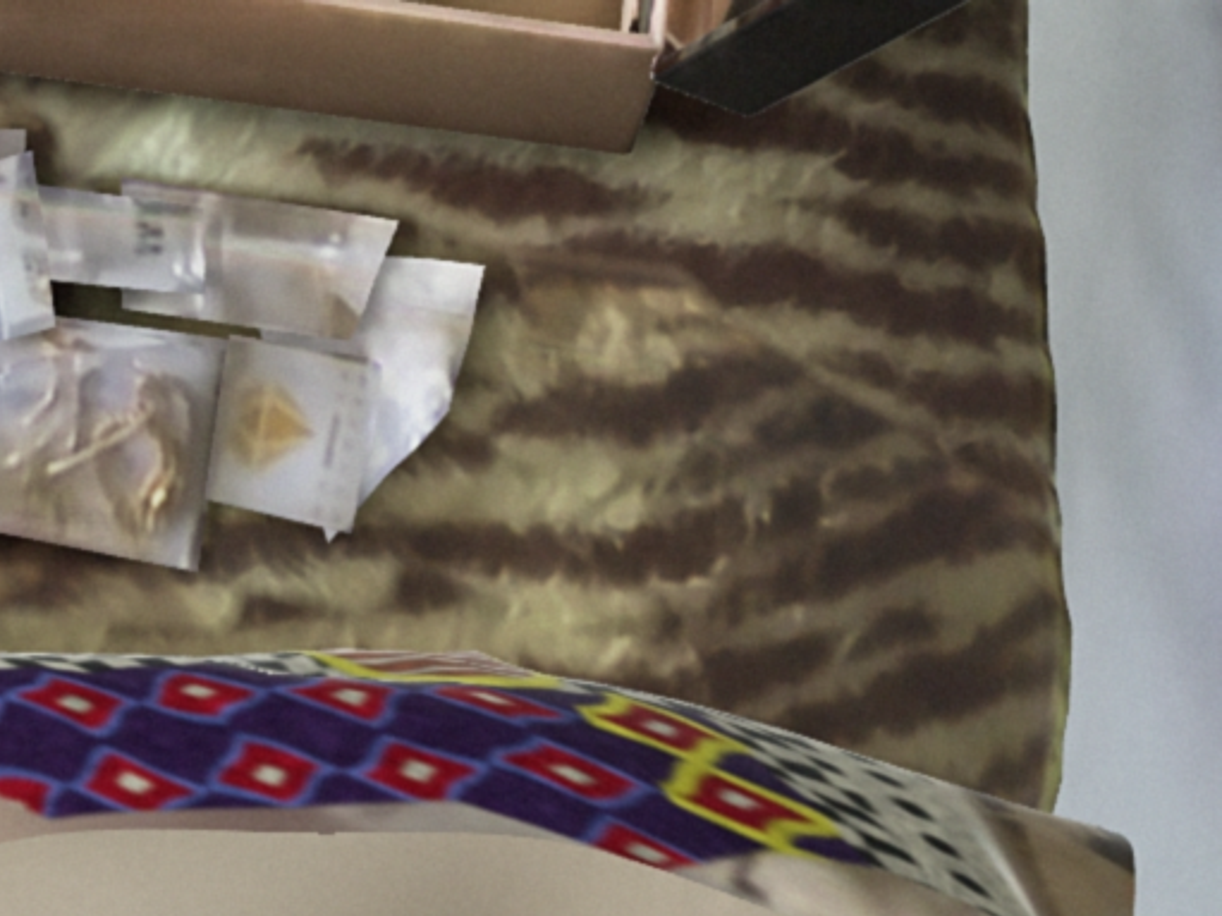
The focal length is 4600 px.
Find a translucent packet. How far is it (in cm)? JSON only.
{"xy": [170, 247], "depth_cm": 101.5}
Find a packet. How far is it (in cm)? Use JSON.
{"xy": [314, 453], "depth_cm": 100.5}
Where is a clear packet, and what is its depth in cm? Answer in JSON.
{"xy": [249, 240], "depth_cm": 102.0}
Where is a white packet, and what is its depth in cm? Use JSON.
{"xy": [398, 319], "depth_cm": 102.0}
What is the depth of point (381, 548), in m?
1.004
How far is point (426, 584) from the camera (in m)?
1.004
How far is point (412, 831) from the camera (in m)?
0.724
